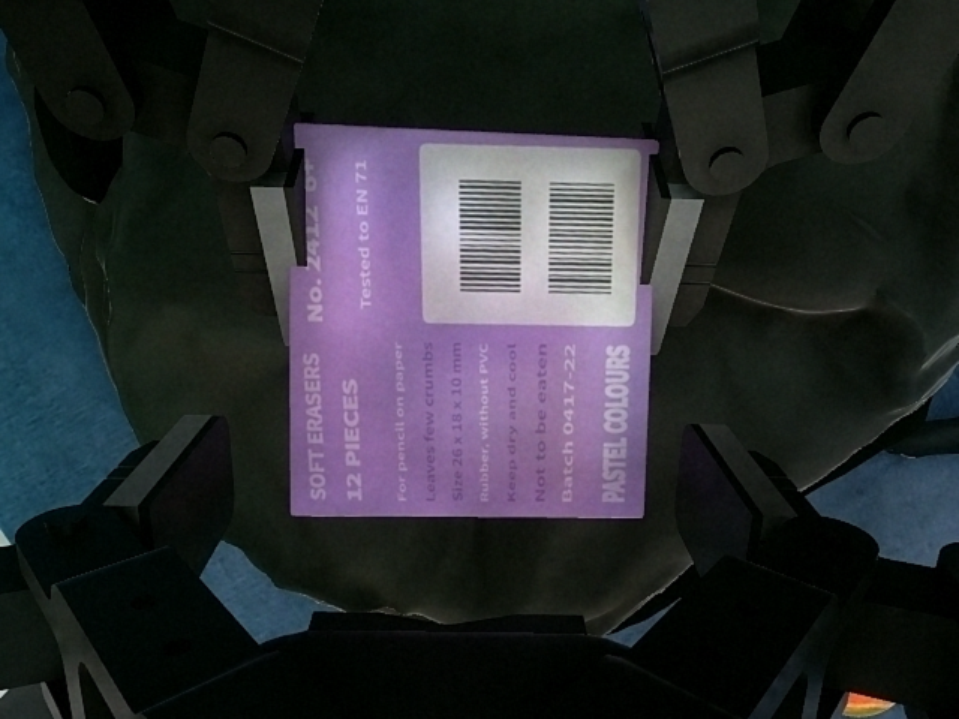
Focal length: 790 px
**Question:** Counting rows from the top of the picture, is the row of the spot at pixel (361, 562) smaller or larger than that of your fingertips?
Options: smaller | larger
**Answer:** larger

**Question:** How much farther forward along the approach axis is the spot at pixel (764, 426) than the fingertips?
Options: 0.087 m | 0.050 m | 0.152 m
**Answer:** 0.087 m

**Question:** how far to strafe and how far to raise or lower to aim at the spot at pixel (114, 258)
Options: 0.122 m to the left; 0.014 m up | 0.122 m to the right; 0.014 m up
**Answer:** 0.122 m to the left; 0.014 m up

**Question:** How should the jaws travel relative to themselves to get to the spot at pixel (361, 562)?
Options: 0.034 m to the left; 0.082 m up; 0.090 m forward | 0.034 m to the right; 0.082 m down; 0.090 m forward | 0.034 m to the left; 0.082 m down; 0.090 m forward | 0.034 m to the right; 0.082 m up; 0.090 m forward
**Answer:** 0.034 m to the left; 0.082 m down; 0.090 m forward

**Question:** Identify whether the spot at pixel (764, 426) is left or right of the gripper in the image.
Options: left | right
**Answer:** right

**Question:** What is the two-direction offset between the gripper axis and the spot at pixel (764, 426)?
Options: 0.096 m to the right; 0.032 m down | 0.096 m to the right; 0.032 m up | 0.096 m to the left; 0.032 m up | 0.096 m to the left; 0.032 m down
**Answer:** 0.096 m to the right; 0.032 m down

